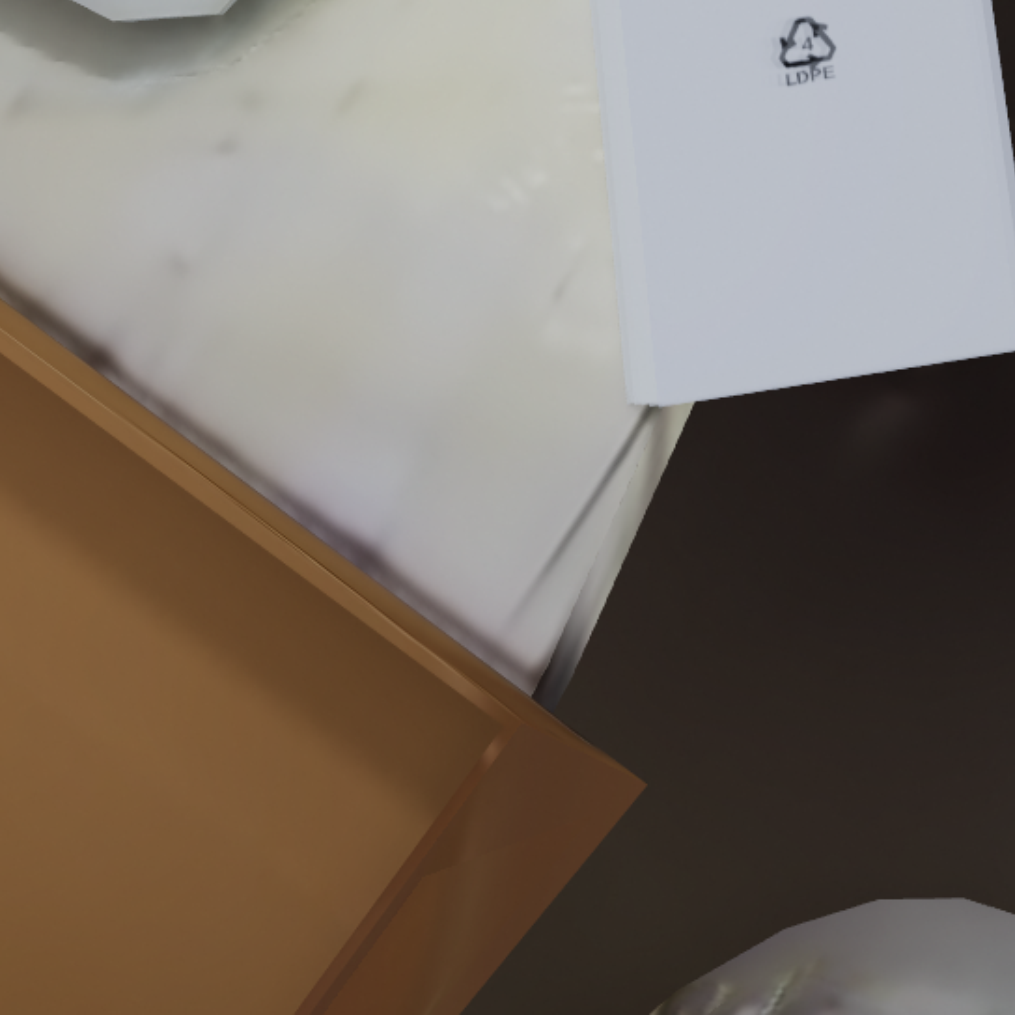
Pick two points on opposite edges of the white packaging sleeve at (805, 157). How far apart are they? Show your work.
Actual span ≈ 10.8 cm
Opposite edges: (636, 174), (1011, 138)
Span in pixels = √((1011 − 636)² + (174 − 138)²) = 377 px
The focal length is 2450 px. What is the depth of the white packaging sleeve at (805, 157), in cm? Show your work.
Depth = focal length × actual span / span in pixels = 2450 × 10.8 / 377 = 70.2 cm
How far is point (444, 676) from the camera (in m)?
0.640
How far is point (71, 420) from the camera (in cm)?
74.8
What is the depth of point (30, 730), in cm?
72.7
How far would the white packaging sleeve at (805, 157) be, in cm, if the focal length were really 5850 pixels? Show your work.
Depth = focal length × actual span / span in pixels = 5850 × 10.8 / 377 = 167.6 cm
